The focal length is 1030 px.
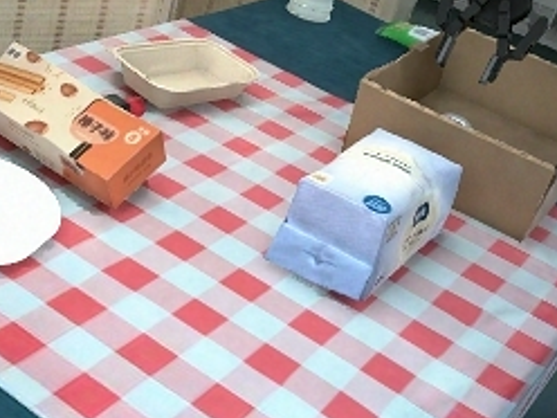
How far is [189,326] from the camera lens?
0.931 metres

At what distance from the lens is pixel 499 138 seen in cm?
150.3

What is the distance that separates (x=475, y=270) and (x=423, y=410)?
0.274 metres

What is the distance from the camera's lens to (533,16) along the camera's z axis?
1298mm

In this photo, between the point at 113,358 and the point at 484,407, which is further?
the point at 484,407

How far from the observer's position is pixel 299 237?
1049 mm

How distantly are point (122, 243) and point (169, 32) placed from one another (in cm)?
58.2

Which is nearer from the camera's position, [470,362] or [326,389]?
[326,389]

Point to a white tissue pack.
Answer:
(364, 219)

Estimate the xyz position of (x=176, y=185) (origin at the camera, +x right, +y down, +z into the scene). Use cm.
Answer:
(-11.3, -2.6, 113.8)

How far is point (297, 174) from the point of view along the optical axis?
1.242m

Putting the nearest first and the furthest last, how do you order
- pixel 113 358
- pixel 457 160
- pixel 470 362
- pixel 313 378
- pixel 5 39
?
1. pixel 113 358
2. pixel 313 378
3. pixel 470 362
4. pixel 457 160
5. pixel 5 39

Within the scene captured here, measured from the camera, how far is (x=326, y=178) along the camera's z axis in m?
1.047

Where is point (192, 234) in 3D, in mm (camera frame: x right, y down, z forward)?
(-89, 27, 1061)

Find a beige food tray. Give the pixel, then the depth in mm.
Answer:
(183,59), 1391 mm

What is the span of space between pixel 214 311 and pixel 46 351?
17.8 centimetres

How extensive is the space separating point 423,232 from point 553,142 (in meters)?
0.488

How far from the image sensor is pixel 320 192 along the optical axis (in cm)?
103.3

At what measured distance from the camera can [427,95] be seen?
156.9cm
